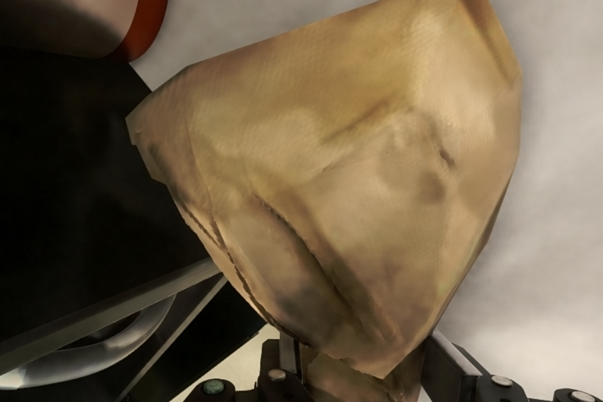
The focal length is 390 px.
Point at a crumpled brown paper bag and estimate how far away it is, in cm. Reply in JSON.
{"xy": [337, 197], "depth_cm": 11.1}
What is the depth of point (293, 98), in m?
0.12
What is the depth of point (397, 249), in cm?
11.7
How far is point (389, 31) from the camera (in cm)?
11.0
